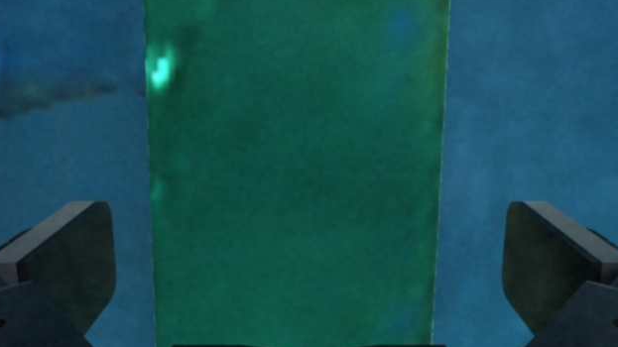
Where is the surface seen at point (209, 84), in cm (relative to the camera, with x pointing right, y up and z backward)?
(-2.3, 2.1, -13.6)

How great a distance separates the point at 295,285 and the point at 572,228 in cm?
7.1

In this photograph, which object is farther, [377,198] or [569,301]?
[377,198]

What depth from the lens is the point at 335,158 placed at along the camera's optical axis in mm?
140

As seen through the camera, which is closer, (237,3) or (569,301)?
(569,301)

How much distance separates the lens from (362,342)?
0.15m

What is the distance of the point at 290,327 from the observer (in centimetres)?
15.1

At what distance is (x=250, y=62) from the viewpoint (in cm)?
13.5

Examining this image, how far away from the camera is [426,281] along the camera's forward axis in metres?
0.15

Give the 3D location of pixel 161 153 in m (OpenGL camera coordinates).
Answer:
(-0.036, 0.005, -0.140)

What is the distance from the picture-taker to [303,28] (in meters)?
0.13

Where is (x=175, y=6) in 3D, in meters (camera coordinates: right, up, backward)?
(-0.031, 0.038, -0.132)

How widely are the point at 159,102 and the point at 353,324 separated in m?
0.07

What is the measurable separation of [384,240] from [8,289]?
9.7cm

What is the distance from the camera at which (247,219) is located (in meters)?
0.14

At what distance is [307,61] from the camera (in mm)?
135

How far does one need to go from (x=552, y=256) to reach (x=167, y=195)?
0.09 metres

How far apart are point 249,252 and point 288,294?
0.01 m

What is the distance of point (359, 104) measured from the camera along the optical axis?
0.450ft
